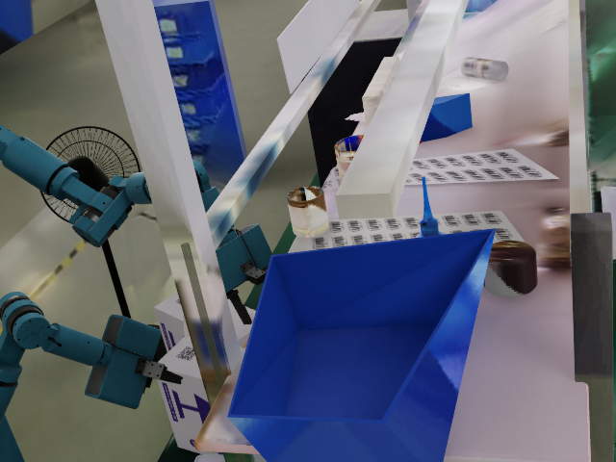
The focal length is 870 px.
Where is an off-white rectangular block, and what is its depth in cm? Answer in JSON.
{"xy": [382, 83], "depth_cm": 119.9}
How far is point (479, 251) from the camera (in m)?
1.043
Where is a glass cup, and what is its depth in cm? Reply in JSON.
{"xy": [306, 206], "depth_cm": 131.9}
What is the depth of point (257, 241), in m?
1.728
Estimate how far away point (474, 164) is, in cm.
147.6
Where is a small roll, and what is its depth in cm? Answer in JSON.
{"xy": [480, 71], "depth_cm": 181.9}
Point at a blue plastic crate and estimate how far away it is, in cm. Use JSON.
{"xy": [392, 368], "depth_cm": 102.4}
